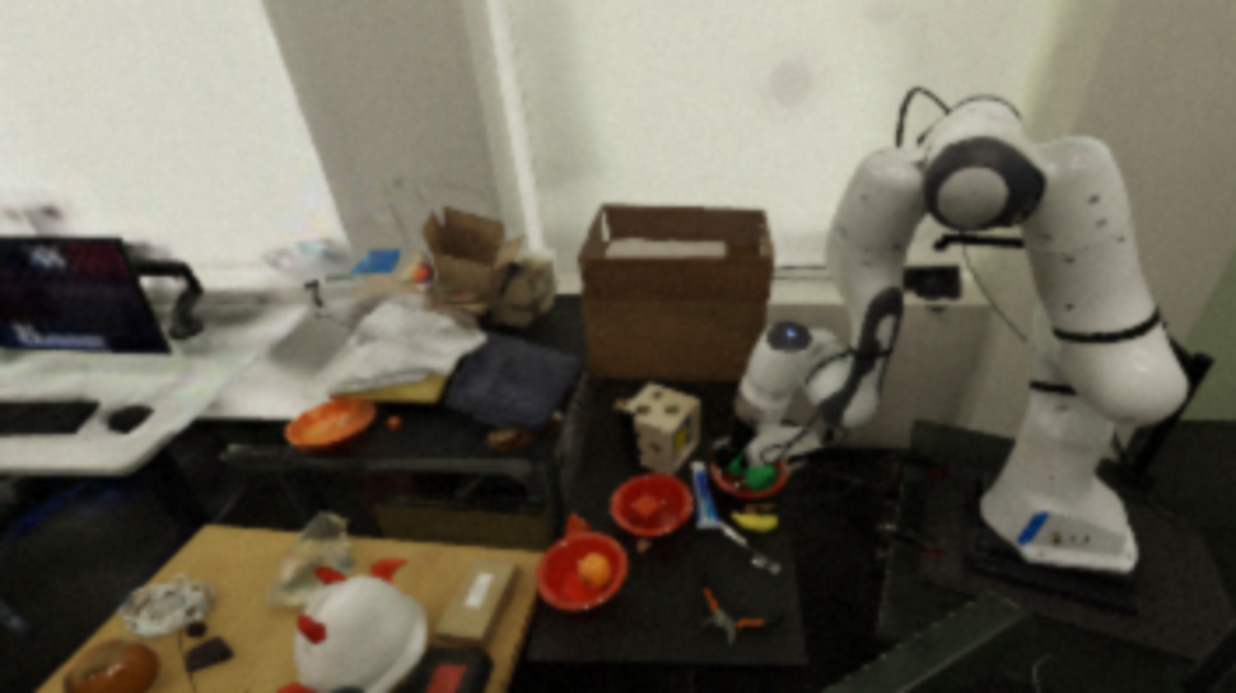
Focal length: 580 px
Relative to the camera, the large cardboard box at <705, 306> sits at a depth of 5.2 feet.
The width across the large cardboard box at <705, 306> works out to 1.6 feet.
The camera is separated from the wooden toy box at <677, 435> by 4.6 feet.
As the crow flies, the large cardboard box at <705, 306> to the wooden toy box at <677, 435> is 1.2 feet.
